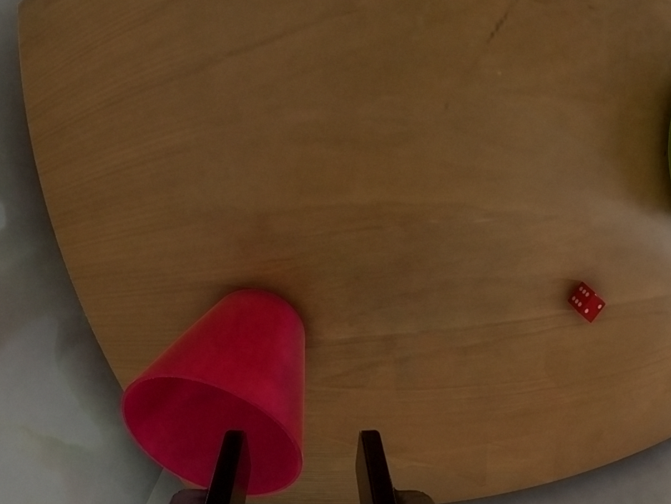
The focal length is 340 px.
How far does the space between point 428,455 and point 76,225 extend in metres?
0.299

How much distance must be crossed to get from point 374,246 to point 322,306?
4.4 centimetres

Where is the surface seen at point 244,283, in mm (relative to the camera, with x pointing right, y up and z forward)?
(-49, -17, 181)

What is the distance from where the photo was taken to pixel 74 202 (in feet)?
0.551

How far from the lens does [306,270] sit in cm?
17.6

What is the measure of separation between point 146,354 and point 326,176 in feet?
0.564

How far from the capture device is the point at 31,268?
7.48 inches

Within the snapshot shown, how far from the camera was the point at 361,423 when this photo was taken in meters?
0.214

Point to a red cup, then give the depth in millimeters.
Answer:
[164,407], 138 millimeters

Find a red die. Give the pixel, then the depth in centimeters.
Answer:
[591,302], 15.5 centimeters

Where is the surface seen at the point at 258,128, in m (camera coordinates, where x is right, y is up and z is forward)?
(-0.035, 0.059, 0.152)

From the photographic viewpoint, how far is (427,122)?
0.147 m

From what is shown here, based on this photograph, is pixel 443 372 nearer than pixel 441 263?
No

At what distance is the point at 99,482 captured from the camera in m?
0.206

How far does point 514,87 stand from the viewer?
0.137 m

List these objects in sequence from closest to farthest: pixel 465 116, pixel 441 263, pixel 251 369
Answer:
pixel 251 369 < pixel 465 116 < pixel 441 263

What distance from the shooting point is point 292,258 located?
0.571 feet

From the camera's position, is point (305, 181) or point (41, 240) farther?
point (41, 240)

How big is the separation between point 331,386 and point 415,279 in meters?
0.087
